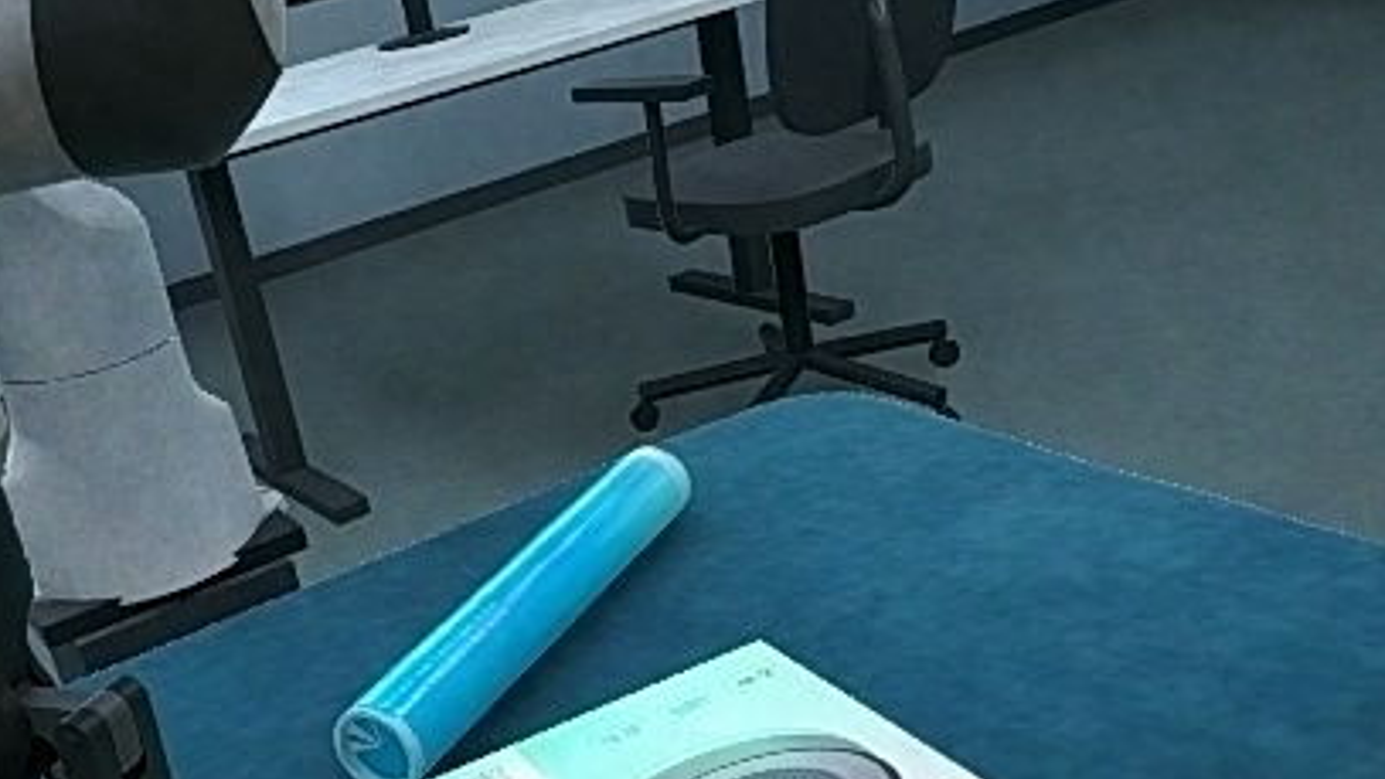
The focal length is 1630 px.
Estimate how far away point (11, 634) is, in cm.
42.6
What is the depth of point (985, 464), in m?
0.942
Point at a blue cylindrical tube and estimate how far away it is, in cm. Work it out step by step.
Position in the image: (580, 542)
Opposite edges: (483, 587), (545, 649)
Size in pixels = sqrt((545 - 483)**2 + (649 - 587)**2) = 88 px
Actual size ~ 4.3 cm
Depth = focal length * actual size / size in pixels = 1630 * 4.3 / 88 = 79.6 cm
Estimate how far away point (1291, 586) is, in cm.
75.2
